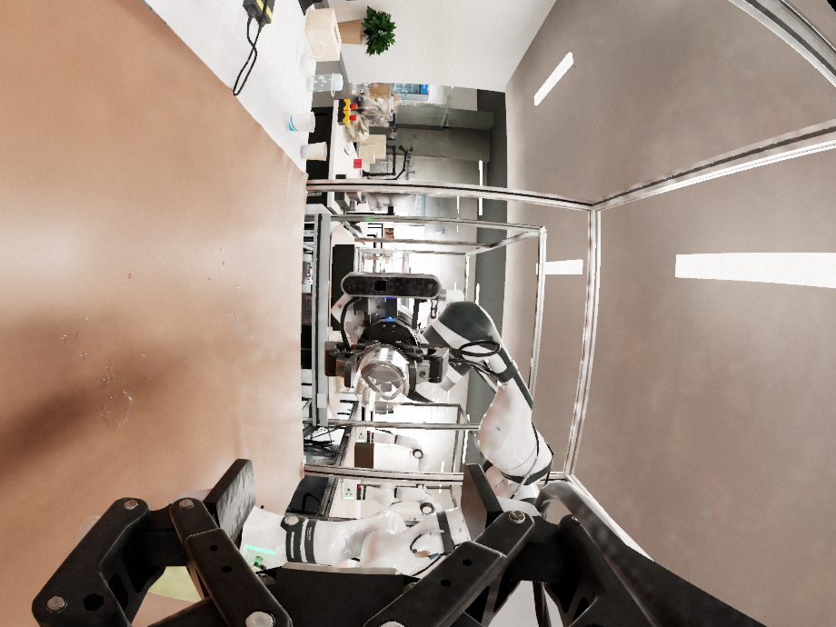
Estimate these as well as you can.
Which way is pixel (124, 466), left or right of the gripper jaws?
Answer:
Left
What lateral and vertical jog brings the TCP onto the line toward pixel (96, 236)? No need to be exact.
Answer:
Left by 34 cm / up by 15 cm
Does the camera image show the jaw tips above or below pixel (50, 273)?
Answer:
Below
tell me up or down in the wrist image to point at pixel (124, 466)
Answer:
Down
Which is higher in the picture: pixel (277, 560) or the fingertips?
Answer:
The fingertips
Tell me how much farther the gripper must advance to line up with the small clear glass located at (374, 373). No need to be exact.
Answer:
13 cm
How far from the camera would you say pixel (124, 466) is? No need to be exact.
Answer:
41 cm
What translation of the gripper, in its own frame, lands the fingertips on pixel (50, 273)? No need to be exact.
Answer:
Left by 34 cm / up by 11 cm / forward by 14 cm
